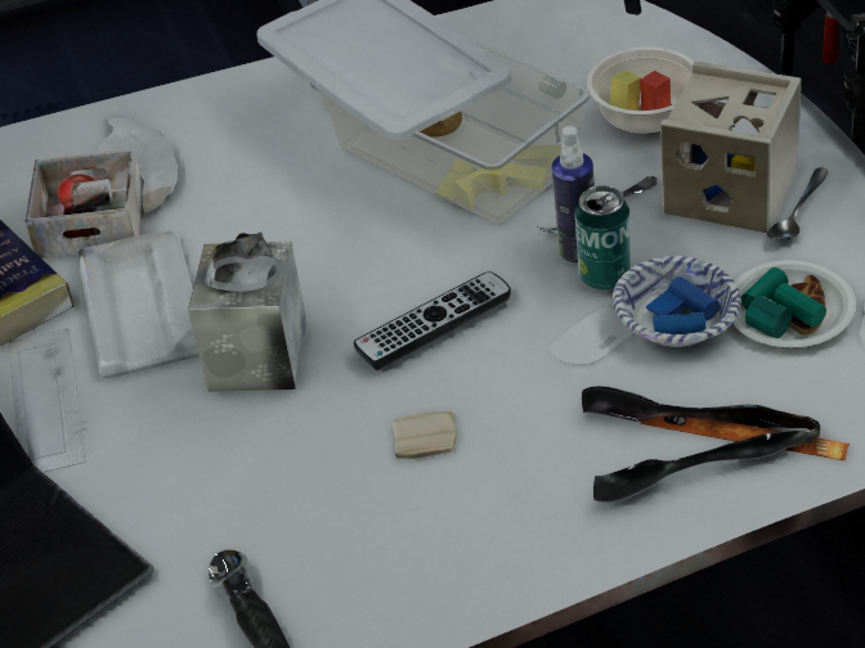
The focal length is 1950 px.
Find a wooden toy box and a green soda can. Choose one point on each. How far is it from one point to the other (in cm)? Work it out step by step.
Wooden toy box: at (771, 144), depth ≈ 234.2 cm
Green soda can: at (610, 216), depth ≈ 229.4 cm
Difference across the image ≈ 21.5 cm
Depth difference = 234.2 − 229.4 = 4.8 cm
Straight-line distance = √(difference across the image² + depth difference²) = √(21.5² + 4.8²) = 22.0 cm
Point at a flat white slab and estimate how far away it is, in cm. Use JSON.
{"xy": [573, 351], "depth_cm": 229.1}
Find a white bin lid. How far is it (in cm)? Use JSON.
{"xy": [389, 62], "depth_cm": 256.4}
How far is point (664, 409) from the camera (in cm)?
218.0
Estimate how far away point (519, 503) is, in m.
2.118
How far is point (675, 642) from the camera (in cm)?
289.5
